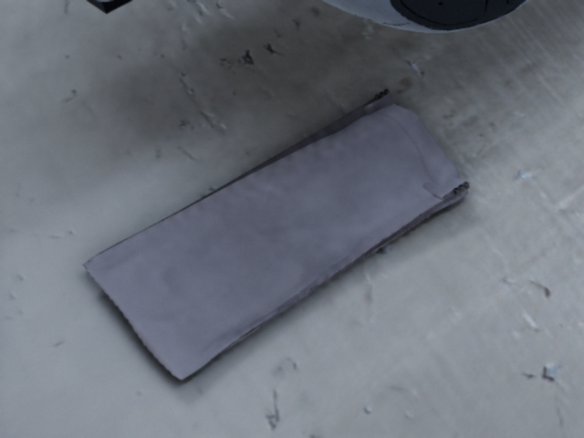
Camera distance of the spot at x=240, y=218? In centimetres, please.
approximately 97.5 centimetres
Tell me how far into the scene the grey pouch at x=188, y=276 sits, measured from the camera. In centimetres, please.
approximately 96.1 centimetres
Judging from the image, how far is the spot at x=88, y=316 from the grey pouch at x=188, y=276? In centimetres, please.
approximately 5.4 centimetres
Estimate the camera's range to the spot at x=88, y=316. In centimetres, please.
approximately 96.7 centimetres
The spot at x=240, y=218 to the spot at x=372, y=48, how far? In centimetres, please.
approximately 13.9 centimetres
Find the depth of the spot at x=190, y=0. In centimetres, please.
approximately 107.5 centimetres
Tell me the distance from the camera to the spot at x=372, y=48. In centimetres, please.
approximately 105.4 centimetres
